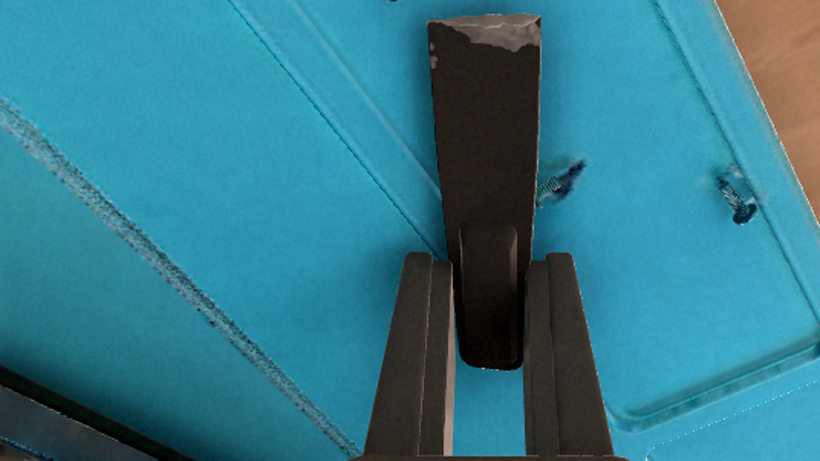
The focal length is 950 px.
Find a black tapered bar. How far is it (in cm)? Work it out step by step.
Position in the image: (496, 196)
Edge pixels: (440, 192), (535, 192)
Apparent size = 535 − 440 = 95 px
Real size ≈ 1.4 cm
Distance from the camera = focal length × real size ÷ apparent size = 950 × 1.4 ÷ 95 = 14.0 cm
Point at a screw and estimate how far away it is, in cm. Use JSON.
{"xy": [741, 210], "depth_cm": 14.6}
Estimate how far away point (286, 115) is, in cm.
13.6
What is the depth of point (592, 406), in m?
0.12
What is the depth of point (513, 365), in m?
0.15
